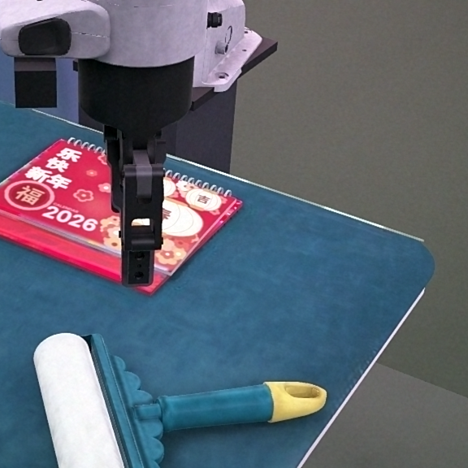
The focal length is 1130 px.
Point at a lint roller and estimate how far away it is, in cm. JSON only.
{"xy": [85, 369], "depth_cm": 85.0}
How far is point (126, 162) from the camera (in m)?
0.722
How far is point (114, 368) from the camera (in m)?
0.877
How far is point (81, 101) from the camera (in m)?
0.726
